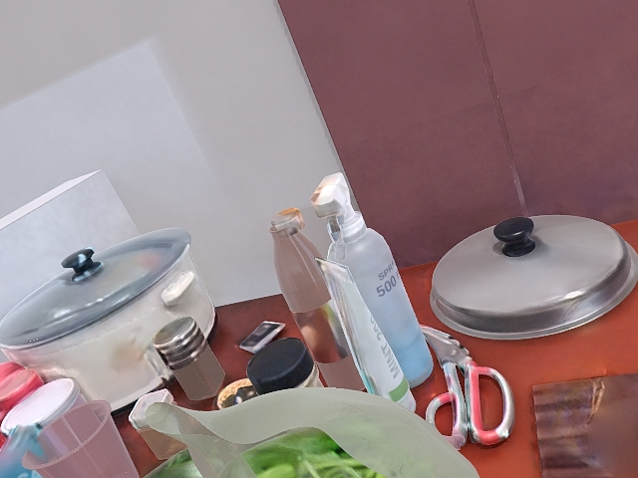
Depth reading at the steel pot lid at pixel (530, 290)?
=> 580 millimetres.
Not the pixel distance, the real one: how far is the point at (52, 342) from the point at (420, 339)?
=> 467 millimetres.
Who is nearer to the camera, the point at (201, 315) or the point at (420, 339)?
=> The point at (420, 339).
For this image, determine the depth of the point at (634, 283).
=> 572 millimetres.
